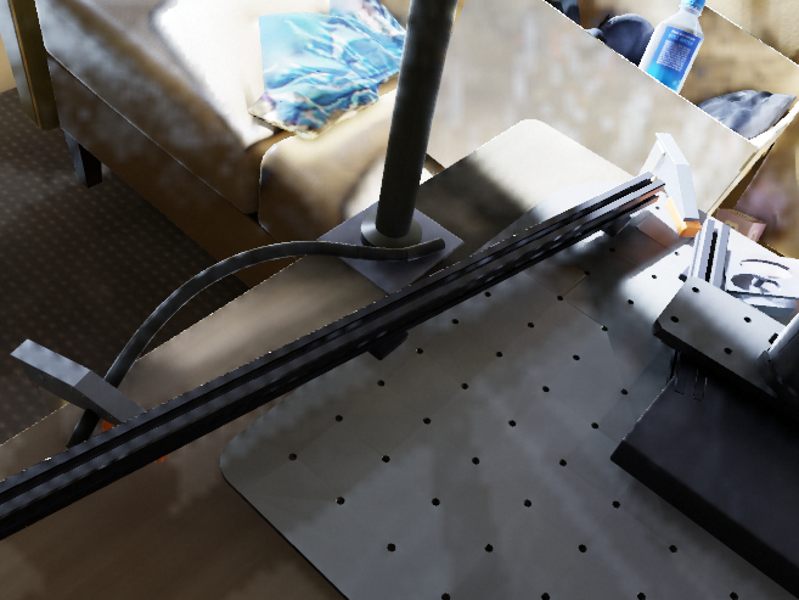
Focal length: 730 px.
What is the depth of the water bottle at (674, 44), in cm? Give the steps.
Real span ≈ 6.5 cm
Endpoints: (653, 35), (696, 55)
Span in pixels = √((696 − 653)² + (55 − 35)²) = 47 px
Depth = focal length × real span ÷ span in pixels = 730 × 6.5 ÷ 47 = 101.0 cm
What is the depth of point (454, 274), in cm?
51.3
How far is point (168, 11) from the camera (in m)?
1.208
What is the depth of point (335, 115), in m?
1.118
